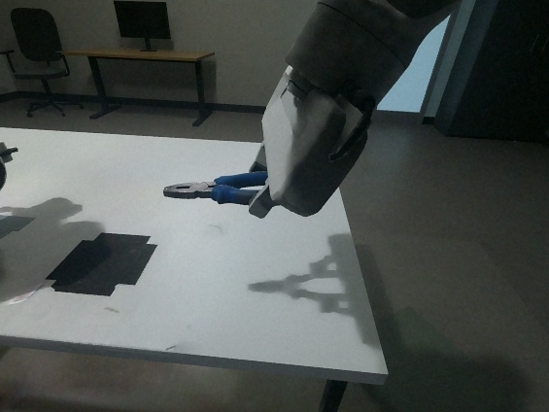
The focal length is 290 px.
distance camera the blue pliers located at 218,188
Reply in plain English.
About 28.8cm.
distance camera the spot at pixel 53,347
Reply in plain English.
About 35.7cm.
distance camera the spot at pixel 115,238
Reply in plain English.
About 51.5cm.
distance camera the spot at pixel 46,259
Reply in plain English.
About 46.2cm.
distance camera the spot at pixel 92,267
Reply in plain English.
About 45.3cm.
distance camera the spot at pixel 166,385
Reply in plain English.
About 99.7cm.
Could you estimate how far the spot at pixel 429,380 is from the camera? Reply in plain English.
Maybe 107.0cm.
